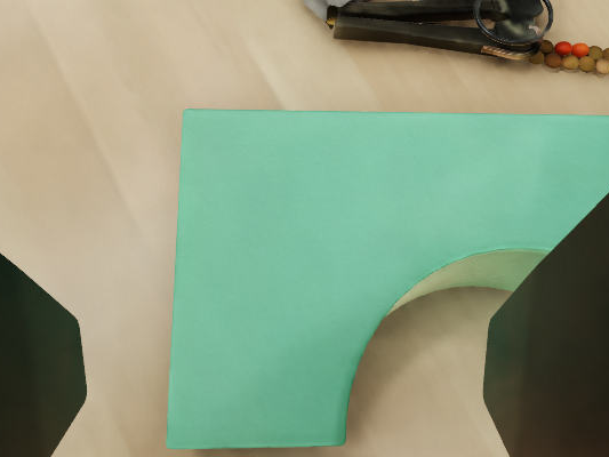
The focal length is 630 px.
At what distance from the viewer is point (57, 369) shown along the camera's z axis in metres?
0.075

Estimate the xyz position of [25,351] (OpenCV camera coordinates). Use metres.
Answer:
(-0.029, 0.013, 0.067)

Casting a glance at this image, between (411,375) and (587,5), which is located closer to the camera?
(411,375)

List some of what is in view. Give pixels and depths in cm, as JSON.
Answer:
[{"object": "large green block", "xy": [345, 218], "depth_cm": 13.8}]

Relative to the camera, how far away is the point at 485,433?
0.527 feet

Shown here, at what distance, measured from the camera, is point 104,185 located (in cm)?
17.7

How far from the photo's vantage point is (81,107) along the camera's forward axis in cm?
18.4

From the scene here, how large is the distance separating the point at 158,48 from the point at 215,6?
0.023 metres

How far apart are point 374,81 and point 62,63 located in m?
0.093

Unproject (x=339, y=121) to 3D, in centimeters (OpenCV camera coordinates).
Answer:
(0.8, -2.5, 14.5)

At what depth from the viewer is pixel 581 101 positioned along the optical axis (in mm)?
193

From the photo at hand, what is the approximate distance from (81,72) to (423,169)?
0.108 meters

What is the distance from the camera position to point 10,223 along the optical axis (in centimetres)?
17.2

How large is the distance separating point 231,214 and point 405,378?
0.214 ft

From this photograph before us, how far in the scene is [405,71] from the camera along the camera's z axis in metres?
0.193

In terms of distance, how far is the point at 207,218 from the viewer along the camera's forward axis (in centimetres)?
13.6

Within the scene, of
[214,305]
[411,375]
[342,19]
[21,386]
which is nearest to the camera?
[21,386]

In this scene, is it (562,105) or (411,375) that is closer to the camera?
(411,375)
